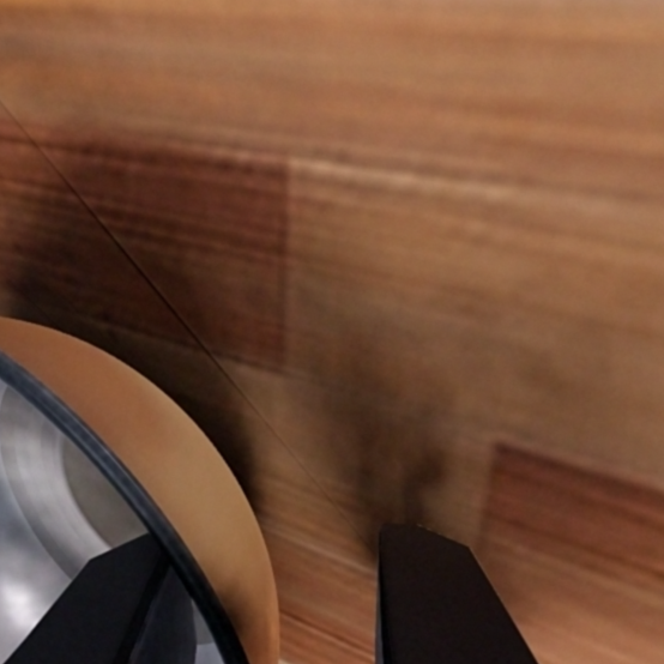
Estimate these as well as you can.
Input: How far into the scene is pixel 511,488, counting from the camera?
(1) 13.1cm
(2) 7.3cm
(3) 4.1cm
Output: (2)
Input: In this picture, how far from the camera is pixel 83,265?
(1) 79.1cm
(2) 9.6cm
(3) 39.1cm
(4) 19.4cm
Output: (2)
Input: For pixel 235,72 and pixel 60,562, which is farther from the camera?
(1) pixel 235,72
(2) pixel 60,562
Output: (2)
Input: How far is pixel 83,265 away from pixel 580,553?
(1) 18.1cm
(2) 4.0cm
(3) 8.6cm
Output: (3)
Input: what depth is pixel 297,213 at
(1) 3.1cm
(2) 4.8cm
(3) 11.4cm
(4) 7.4cm
Output: (4)
